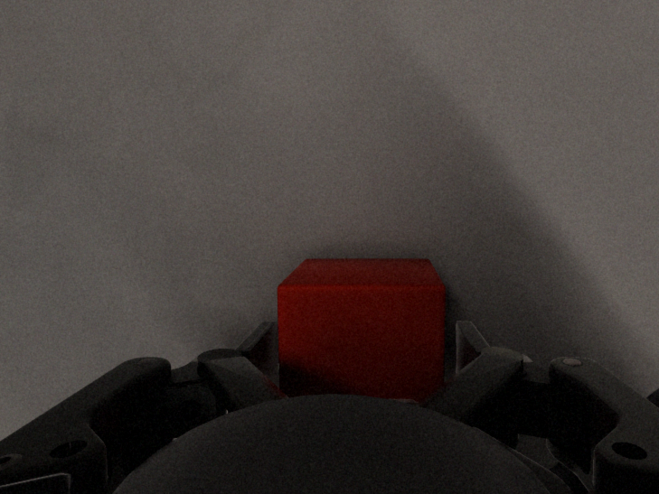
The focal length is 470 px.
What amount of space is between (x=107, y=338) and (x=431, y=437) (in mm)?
202

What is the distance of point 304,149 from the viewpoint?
199 mm

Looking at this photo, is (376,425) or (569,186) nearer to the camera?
(376,425)

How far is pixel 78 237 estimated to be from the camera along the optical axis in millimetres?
216

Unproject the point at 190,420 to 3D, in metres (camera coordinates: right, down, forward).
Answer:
(-0.038, 0.049, 0.139)

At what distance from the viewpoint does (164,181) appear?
20.8 centimetres

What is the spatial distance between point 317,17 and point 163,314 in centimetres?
14.3

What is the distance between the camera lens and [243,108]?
0.200 meters

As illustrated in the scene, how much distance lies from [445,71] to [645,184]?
0.097 meters

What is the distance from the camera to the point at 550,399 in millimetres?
124

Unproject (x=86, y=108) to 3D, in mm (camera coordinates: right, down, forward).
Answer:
(-101, -58, 208)

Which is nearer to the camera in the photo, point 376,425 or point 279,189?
point 376,425

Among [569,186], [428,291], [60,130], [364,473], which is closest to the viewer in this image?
[364,473]

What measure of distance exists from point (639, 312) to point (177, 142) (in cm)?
21.1

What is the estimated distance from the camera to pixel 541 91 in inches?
7.28

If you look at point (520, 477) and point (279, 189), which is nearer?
point (520, 477)

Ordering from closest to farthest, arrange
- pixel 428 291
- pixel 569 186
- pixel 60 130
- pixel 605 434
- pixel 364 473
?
pixel 364 473
pixel 605 434
pixel 428 291
pixel 569 186
pixel 60 130

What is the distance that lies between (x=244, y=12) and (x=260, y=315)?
0.127m

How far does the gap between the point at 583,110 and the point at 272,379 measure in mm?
165

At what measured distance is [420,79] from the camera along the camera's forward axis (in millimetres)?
190

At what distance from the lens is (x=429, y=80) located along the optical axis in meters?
0.190

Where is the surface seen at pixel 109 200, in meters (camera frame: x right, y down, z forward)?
(-0.093, -0.020, 0.212)

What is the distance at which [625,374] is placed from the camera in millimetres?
196
